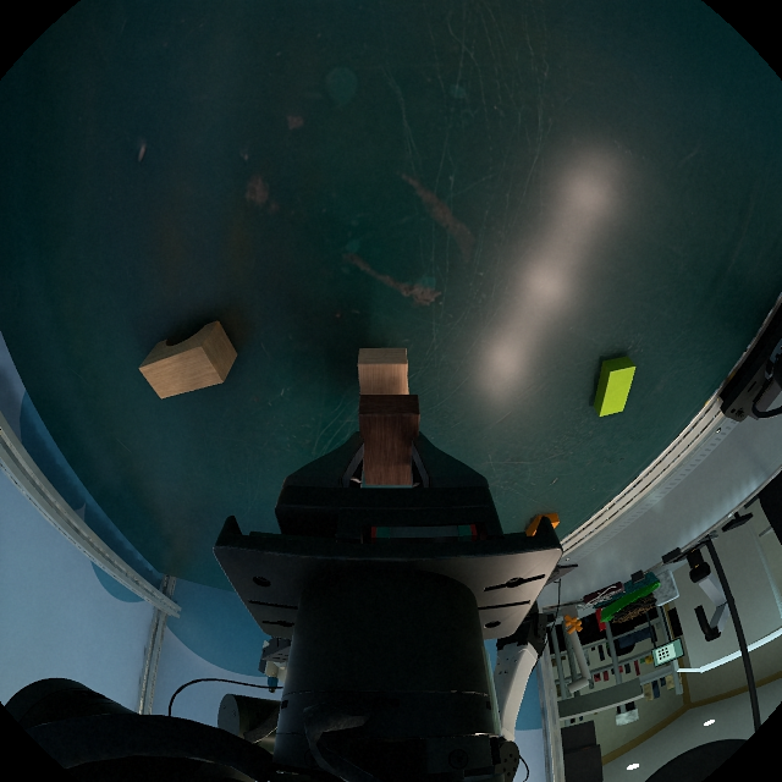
Check whether the natural wood arch block at (196, 363) sits less than 7cm away from the jaw tips.
A) Yes
B) No
Answer: B
Should the hand be moved left or right to match up with the green block at (613, 379)?
A) right
B) left
Answer: A
Compute the depth of the green block at (613, 379) in camera coordinates.
A) 44cm
B) 31cm
C) 22cm
Answer: C
